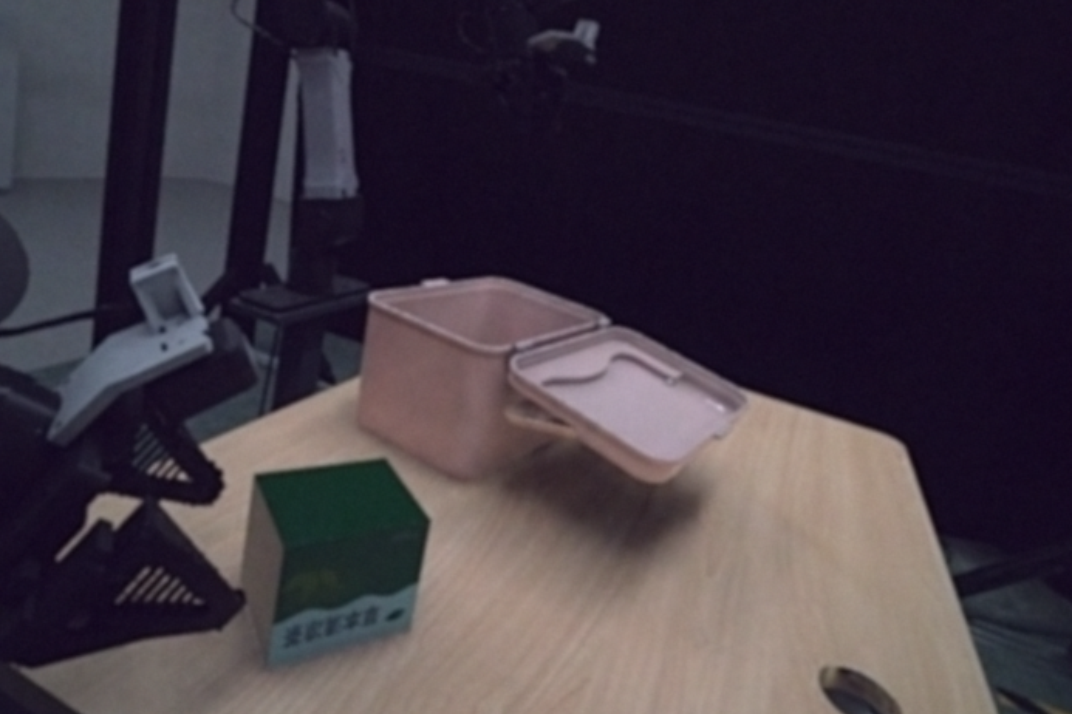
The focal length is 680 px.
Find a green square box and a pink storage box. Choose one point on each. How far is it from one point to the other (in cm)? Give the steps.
Green square box: at (310, 605), depth ~ 36.1 cm
Pink storage box: at (531, 370), depth ~ 57.2 cm
Gap across the image ~ 14.4 cm
Depth gap = 57.2 - 36.1 = 21.1 cm
Straight-line distance = sqrt(gap across the image**2 + depth gap**2) = sqrt(14.4**2 + 21.1**2) = 25.5 cm
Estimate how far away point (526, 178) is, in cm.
209.5
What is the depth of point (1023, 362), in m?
1.70
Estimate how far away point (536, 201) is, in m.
2.10
